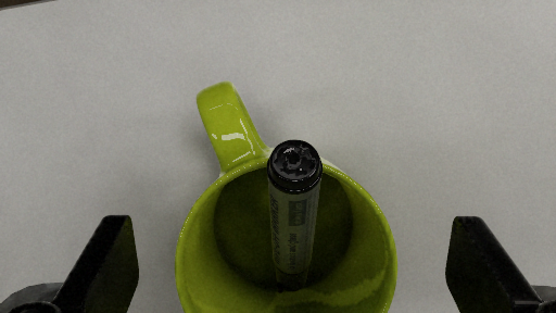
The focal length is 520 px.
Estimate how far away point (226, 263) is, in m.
0.280
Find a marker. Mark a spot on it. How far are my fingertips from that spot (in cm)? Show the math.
Where the fingertips would meet: pixel (291, 220), depth ≈ 15.3 cm
Marker: pixel (289, 234), depth ≈ 20.1 cm
Ahead = object depth − fingertip depth = 20.1 − 15.3 = 4.8 cm
Right of the fingertips ≈ 0.1 cm
Down from the fingertips ≈ 1.1 cm
Straight-line distance = √(ahead² + right² + down²) = √(4.8² + 0.1² + 1.1²) = 4.9 cm
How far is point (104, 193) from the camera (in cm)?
28.8
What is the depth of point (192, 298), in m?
0.202
